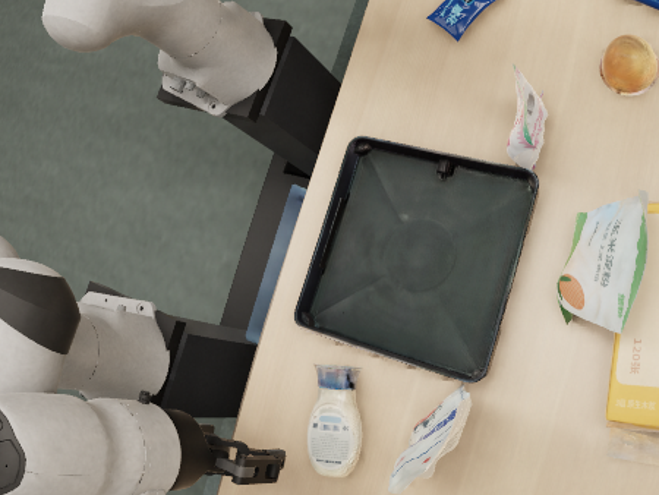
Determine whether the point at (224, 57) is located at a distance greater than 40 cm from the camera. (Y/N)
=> Y.
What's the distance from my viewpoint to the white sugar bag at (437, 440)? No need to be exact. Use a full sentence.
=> The camera is separated from the white sugar bag at (437, 440) by 73 cm.
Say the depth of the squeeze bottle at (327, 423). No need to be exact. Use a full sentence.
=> The squeeze bottle at (327, 423) is at a depth of 89 cm.
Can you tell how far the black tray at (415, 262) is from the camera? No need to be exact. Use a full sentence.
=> In camera coordinates, the black tray at (415, 262) has a depth of 92 cm.
